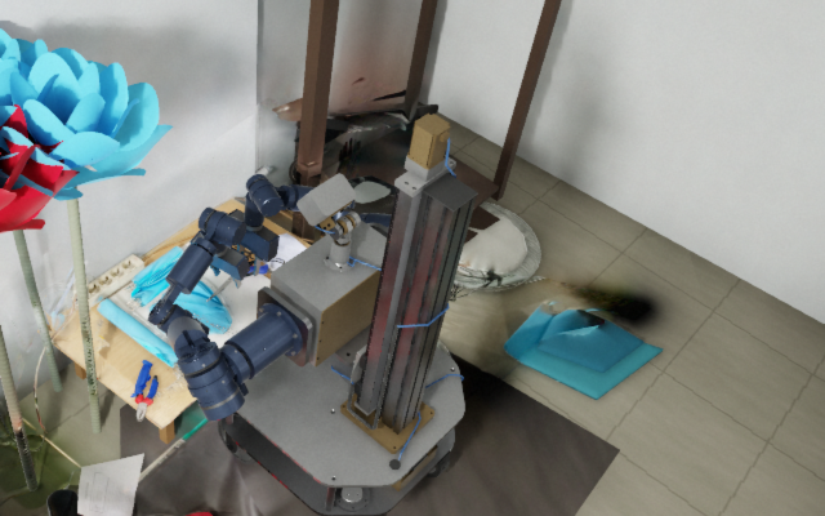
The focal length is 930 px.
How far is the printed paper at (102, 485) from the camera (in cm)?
244.3
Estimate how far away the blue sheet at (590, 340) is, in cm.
314.4
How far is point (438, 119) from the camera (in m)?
1.791
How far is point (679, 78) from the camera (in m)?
3.277
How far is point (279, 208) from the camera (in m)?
2.472
